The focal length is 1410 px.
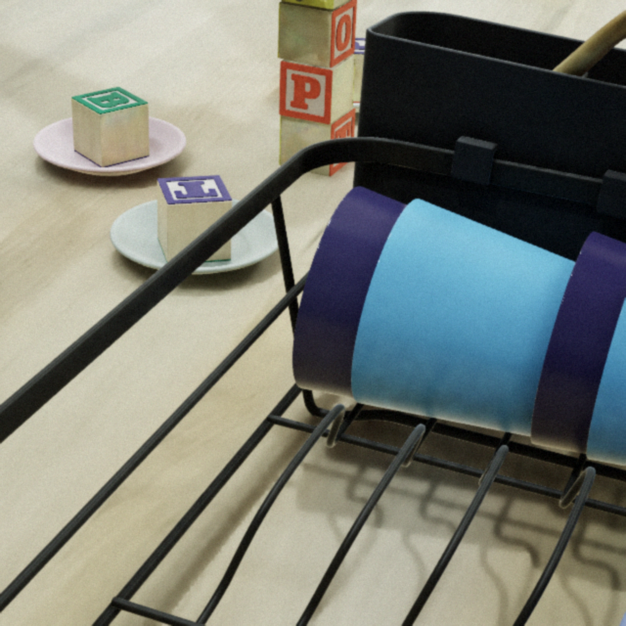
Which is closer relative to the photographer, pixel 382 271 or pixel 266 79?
pixel 382 271

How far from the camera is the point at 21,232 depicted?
0.666 metres

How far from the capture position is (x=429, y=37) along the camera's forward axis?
0.551 m

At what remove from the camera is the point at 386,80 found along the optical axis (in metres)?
0.513

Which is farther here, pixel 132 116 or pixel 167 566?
pixel 132 116

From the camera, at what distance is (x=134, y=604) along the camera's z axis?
1.318 ft

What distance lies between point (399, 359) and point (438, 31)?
0.516 feet

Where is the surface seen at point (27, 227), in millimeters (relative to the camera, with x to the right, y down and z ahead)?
(-136, -41, 671)

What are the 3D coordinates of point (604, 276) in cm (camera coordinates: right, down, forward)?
(9.1, -1.1, 44.1)

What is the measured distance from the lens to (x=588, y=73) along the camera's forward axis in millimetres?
535

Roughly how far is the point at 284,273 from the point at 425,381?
0.078 m

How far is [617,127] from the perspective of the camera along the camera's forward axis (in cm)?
48.7

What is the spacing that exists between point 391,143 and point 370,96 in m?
0.019

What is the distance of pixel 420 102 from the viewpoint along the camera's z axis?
51.2 centimetres

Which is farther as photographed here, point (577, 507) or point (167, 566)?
point (167, 566)

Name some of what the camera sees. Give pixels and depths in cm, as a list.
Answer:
- small pink dish (55, 137): 75.0 cm
- wooden block (102, 141): 71.9 cm
- black wire rack (412, 445): 42.0 cm
- beaker (586, 358): 43.4 cm

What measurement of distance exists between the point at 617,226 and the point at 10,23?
0.567 meters

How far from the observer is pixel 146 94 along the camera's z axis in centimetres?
83.6
